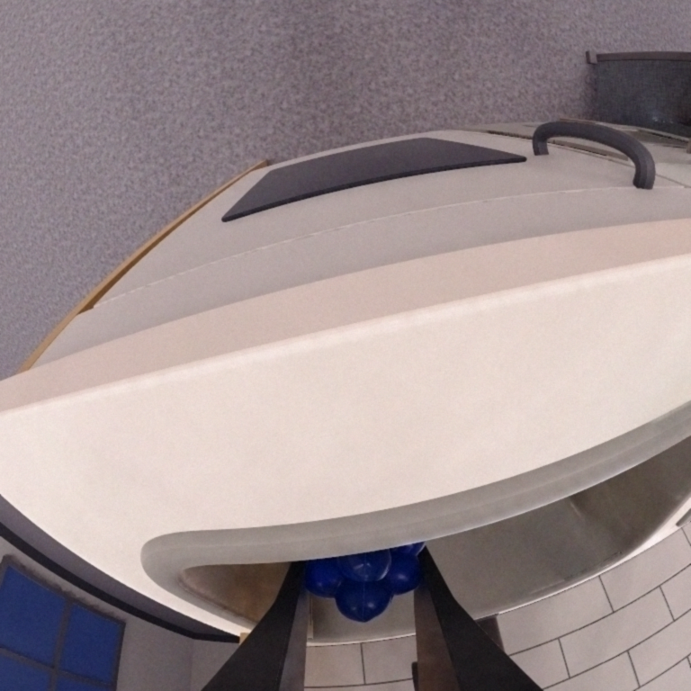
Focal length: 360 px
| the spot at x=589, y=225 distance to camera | 7.3 cm |
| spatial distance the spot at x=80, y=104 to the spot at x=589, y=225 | 82.9 cm |
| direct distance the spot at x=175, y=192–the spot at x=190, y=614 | 67.9 cm |
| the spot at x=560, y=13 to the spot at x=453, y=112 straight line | 36.8 cm |
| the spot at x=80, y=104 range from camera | 44.9 cm |
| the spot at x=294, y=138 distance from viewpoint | 56.0 cm |
